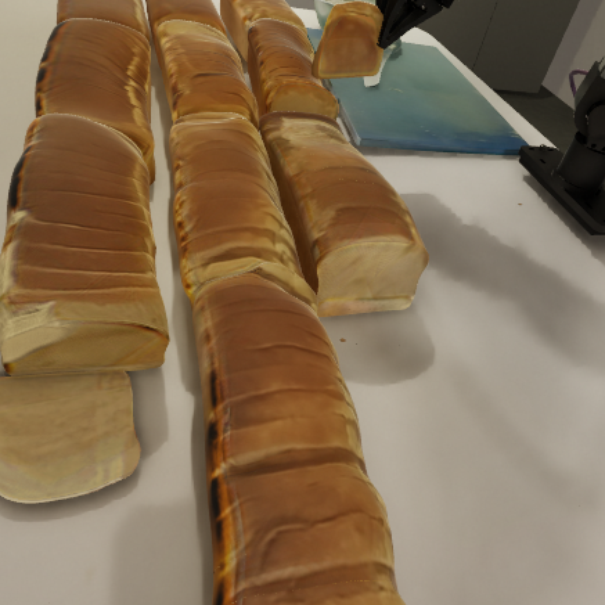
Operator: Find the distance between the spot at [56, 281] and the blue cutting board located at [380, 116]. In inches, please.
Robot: about 22.8 inches
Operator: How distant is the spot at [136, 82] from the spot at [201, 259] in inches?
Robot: about 14.1 inches
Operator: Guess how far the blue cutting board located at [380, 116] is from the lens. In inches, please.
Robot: about 31.1 inches
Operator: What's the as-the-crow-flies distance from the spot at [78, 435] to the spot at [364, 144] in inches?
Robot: about 21.2 inches
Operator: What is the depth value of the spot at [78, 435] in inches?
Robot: about 14.1 inches
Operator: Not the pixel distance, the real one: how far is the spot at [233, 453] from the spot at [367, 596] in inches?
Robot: about 3.7 inches
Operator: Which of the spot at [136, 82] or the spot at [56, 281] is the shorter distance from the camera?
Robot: the spot at [56, 281]
